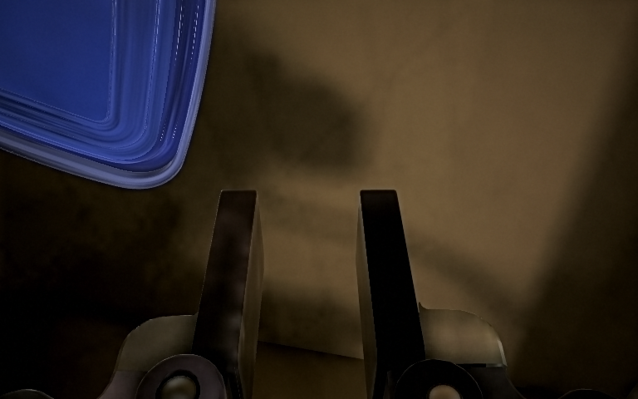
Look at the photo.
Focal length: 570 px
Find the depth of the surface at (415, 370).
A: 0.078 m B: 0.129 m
A
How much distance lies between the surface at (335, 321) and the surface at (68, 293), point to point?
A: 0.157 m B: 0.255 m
A
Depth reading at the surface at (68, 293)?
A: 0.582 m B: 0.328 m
B
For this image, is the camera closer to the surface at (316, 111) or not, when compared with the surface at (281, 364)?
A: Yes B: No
A
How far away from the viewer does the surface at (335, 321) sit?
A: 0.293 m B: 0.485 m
A
